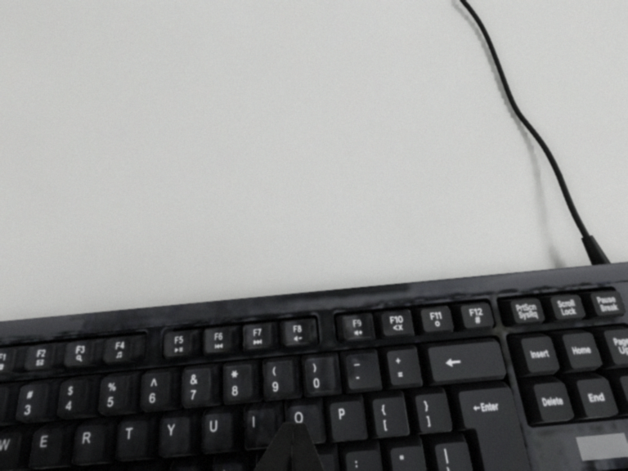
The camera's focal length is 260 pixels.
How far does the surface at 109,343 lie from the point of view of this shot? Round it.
It's 13 centimeters away.
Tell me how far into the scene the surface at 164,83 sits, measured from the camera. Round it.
The depth is 21 centimeters.
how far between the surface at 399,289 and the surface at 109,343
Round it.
Looks like 14 centimeters.
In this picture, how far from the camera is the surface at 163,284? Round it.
It's roughly 16 centimeters from the lens.
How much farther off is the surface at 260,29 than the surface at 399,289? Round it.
Approximately 9 centimeters.
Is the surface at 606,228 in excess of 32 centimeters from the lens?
no
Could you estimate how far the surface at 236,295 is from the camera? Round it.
16 centimeters.
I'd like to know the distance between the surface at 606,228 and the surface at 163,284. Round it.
About 27 centimeters.
